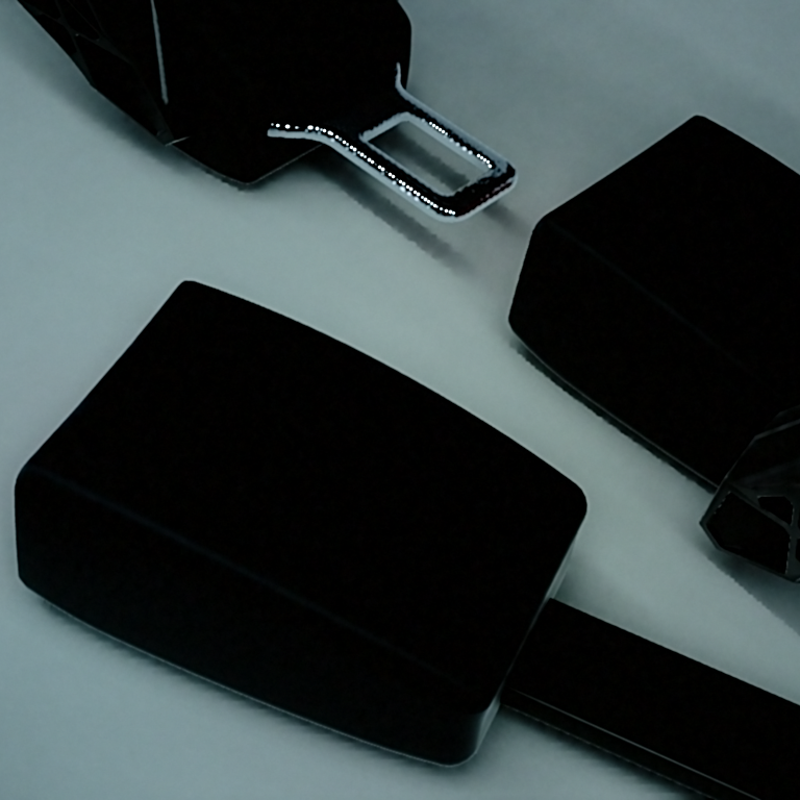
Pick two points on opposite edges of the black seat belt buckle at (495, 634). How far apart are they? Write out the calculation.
Actual size ~ 4.7 cm
Edges: (436, 764), (568, 478)
Size in the image = sqrt((568 - 436)**2 + (764 - 478)**2) = 315 px
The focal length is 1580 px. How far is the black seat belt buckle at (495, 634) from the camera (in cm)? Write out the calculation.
Depth = focal length * actual size / size in the image = 1580 * 4.7 / 315 = 23.6 cm
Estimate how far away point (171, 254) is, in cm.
30.0
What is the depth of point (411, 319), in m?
0.294
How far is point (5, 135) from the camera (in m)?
0.318
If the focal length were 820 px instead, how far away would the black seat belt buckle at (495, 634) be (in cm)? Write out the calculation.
Depth = focal length * actual size / size in the image = 820 * 4.7 / 315 = 12.2 cm
